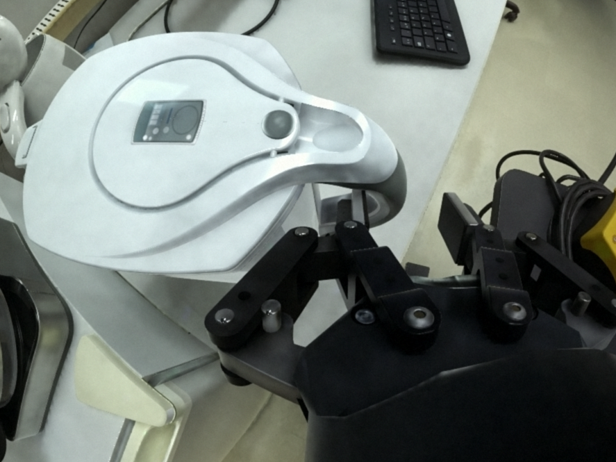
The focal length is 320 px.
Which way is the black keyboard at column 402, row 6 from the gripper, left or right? right
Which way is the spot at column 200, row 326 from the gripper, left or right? left
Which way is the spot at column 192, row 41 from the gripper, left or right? left
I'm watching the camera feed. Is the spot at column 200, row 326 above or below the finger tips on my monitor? below
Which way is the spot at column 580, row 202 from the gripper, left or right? right
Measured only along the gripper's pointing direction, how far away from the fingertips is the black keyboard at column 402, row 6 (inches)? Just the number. 15.9
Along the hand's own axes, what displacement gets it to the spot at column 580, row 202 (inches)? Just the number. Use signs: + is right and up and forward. [8.0, -1.4, 3.3]
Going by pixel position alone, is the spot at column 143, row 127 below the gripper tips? no
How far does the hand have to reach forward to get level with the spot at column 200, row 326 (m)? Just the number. 0.089
